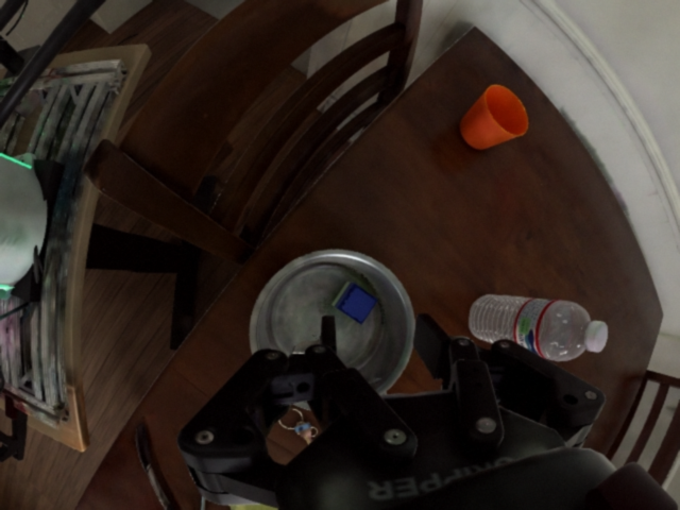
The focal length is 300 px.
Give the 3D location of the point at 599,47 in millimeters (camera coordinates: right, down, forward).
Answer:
(446, -357, 283)

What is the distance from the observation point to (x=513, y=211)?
401 millimetres

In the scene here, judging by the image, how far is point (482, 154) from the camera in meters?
0.396

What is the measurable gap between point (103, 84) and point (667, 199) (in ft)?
3.301

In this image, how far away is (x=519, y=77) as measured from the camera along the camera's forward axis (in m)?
0.432

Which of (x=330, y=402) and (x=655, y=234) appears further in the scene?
(x=655, y=234)

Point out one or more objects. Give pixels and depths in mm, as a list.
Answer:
- clear water bottle [515,317]: 281 mm
- chair [213,88]: 185 mm
- orange cup [486,122]: 324 mm
- blue block [347,304]: 298 mm

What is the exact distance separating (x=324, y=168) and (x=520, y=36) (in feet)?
2.796

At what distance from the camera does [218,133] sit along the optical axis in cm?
21.6

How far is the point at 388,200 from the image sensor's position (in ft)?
1.191

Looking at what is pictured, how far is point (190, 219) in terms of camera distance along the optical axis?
0.718 feet

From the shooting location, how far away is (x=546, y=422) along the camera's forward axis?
74 millimetres

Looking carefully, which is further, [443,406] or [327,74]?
[327,74]

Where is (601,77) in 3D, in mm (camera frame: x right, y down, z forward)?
(457, -310, 311)

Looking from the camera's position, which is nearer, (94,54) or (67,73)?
(67,73)

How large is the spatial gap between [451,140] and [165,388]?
50.4cm

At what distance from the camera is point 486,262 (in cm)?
38.5

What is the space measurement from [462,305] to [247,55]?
0.375 meters
